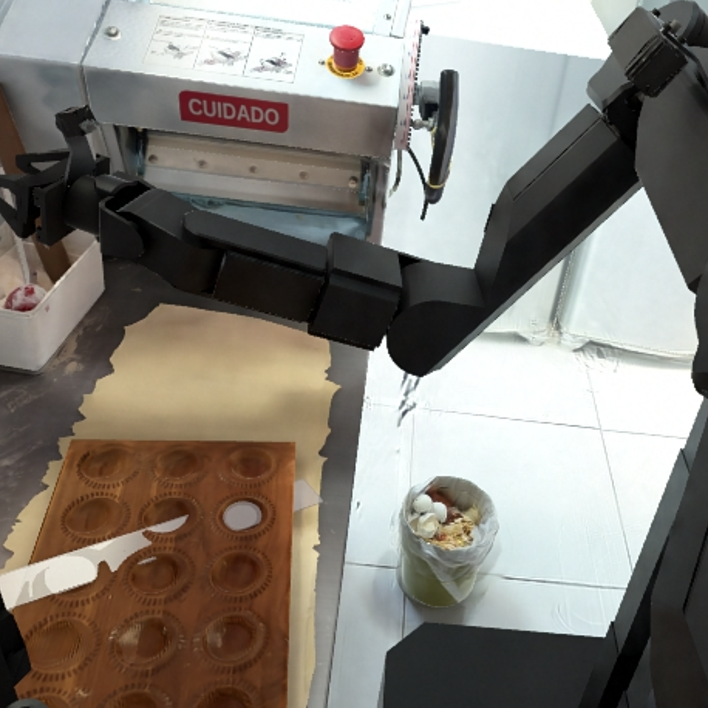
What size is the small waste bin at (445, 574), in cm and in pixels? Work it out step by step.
Real size ≈ 25.8 cm
Edges: (420, 600), (463, 479)
Size in pixels = √((463 − 420)² + (600 − 479)²) = 128 px
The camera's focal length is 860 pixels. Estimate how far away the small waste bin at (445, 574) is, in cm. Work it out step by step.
Depth = focal length × real size ÷ size in pixels = 860 × 25.8 ÷ 128 = 173.3 cm
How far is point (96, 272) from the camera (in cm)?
107.5
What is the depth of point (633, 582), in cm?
104.5
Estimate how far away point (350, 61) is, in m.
1.006
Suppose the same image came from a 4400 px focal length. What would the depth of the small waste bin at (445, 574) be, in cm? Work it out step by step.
Depth = focal length × real size ÷ size in pixels = 4400 × 25.8 ÷ 128 = 886.9 cm
